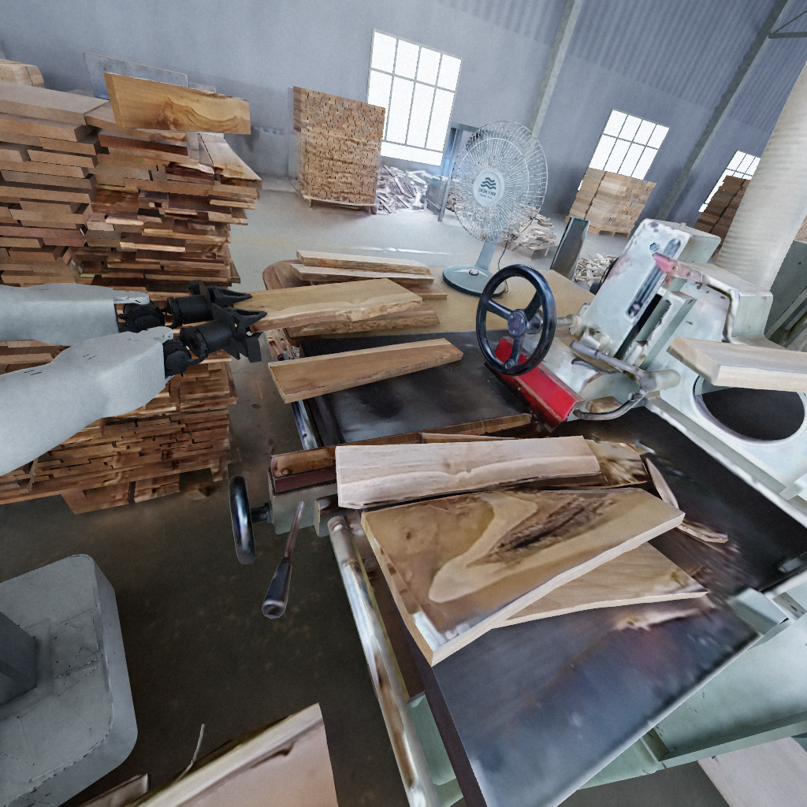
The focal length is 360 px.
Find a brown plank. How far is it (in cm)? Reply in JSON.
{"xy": [386, 362], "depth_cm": 85.6}
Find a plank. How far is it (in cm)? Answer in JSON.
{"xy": [313, 306], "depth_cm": 86.4}
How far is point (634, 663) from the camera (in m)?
0.458
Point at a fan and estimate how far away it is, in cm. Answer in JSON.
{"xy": [496, 202], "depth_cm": 117.9}
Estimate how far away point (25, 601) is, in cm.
92.2
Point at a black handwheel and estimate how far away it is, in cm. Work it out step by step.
Location: (533, 317)
Edges: (516, 264), (516, 375)
Apparent span = 375 - 264 = 111 px
True span ~ 21.9 cm
Depth = focal length * true span / apparent span = 360 * 21.9 / 111 = 71.0 cm
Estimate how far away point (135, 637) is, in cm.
110.9
